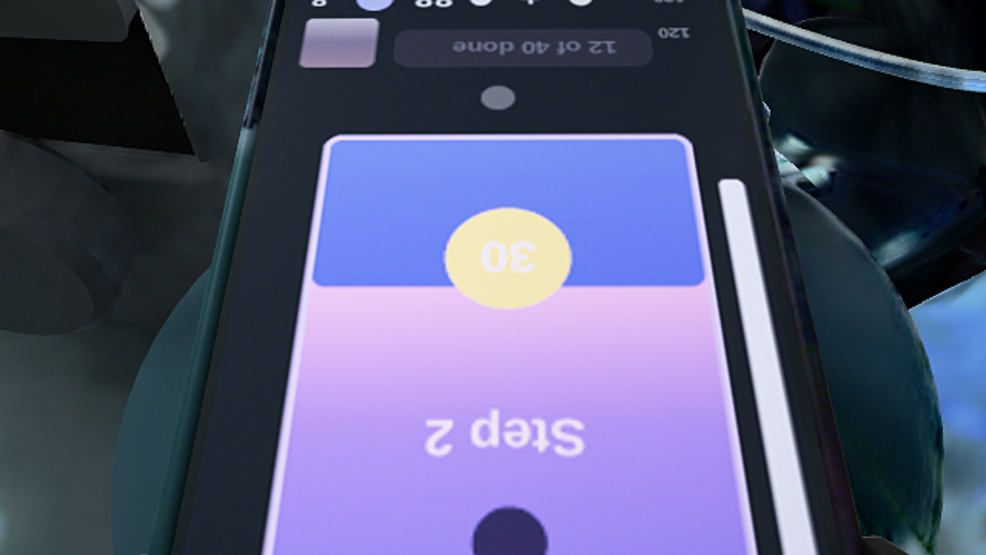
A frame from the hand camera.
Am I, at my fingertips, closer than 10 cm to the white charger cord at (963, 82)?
No.
